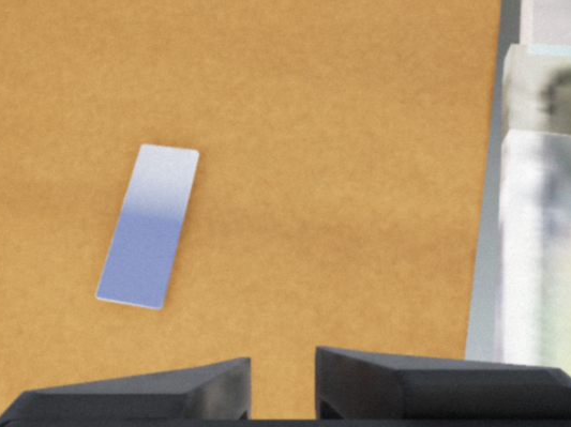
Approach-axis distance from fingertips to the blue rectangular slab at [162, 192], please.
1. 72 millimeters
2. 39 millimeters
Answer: 1.
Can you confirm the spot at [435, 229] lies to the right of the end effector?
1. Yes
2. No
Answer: 1.
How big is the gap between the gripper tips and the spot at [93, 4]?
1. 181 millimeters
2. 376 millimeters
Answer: 1.
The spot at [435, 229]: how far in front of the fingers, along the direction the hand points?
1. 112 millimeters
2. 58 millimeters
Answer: 2.
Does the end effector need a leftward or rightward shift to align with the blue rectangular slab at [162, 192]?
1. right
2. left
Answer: 2.
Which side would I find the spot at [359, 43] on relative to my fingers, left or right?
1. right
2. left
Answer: 1.
